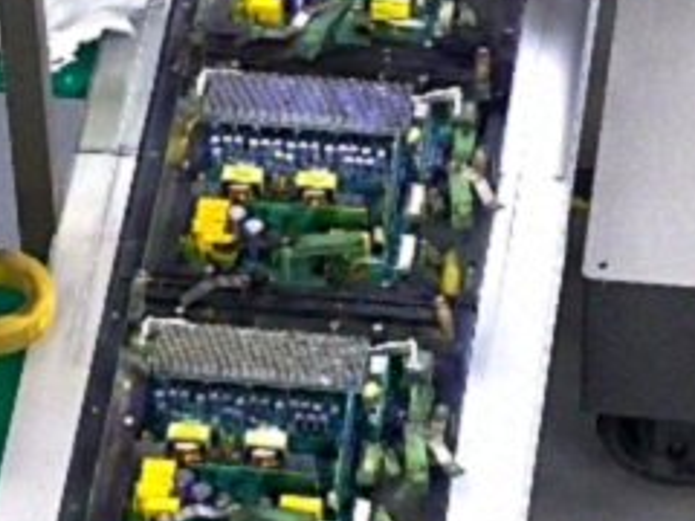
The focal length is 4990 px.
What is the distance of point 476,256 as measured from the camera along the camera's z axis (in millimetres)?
4242

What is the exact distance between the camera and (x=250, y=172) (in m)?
4.300

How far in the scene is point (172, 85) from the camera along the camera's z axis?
4.392 metres

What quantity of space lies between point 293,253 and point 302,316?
0.191 feet

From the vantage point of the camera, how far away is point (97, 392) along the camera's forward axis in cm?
414.7

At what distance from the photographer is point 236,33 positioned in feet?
14.621

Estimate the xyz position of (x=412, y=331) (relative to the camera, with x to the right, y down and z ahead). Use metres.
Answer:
(0.055, 0.060, 4.209)

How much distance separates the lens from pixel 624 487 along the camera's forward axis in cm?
508.7

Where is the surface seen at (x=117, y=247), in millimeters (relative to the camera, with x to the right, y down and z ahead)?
(-197, -11, 4262)

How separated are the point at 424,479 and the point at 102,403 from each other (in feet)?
0.963

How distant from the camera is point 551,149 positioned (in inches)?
170.24

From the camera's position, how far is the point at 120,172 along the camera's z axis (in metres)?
4.320

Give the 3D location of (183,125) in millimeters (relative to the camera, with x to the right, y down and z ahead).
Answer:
(-144, -118, 4378)

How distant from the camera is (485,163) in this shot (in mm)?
4261

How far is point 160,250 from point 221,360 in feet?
0.581
